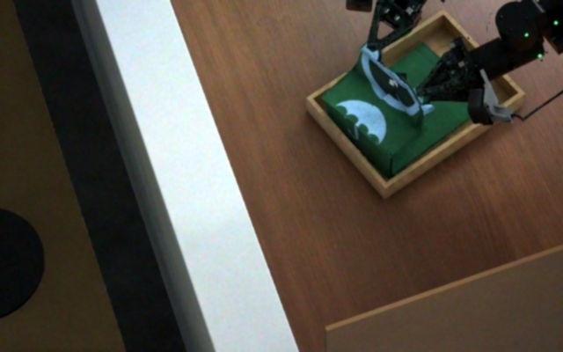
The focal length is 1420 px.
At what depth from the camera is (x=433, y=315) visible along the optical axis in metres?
1.537

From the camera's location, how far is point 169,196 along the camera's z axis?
187.9cm

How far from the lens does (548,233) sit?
2.260 m

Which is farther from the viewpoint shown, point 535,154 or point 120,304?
point 120,304

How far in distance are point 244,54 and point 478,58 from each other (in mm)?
452

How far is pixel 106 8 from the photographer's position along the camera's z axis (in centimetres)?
201.1

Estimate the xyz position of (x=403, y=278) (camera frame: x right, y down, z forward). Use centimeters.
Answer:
(19.2, 16.1, 223.1)

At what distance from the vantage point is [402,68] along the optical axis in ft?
7.867

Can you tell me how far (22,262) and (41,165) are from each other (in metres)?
0.185

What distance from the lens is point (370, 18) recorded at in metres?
2.464

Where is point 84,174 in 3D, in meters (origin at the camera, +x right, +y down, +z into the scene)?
(-0.442, -0.003, 3.190)

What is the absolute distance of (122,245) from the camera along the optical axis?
310.4 cm

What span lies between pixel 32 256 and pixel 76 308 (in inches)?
4.59

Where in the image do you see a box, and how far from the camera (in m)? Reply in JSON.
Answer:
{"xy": [418, 164], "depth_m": 2.281}

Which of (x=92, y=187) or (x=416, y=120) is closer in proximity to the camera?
(x=416, y=120)

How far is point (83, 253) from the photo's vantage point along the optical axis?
7.517 ft

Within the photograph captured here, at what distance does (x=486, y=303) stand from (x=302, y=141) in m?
0.836
